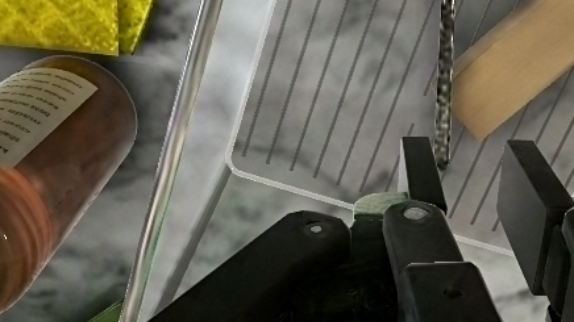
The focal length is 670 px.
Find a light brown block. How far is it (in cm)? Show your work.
Pixel: (528, 34)
Opposite edges: (516, 9), (566, 70)
Apparent span = √((566 - 516)² + (70 - 9)²) = 79 px
Physical span ≈ 2.8 cm
Distance from the camera = focal length × physical span / apparent span = 670 × 2.8 / 79 = 23.7 cm
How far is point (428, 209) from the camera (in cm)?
12.5
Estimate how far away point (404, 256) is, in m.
0.110
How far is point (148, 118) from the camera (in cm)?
25.7
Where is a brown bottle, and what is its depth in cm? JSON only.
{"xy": [21, 158], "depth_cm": 17.6}
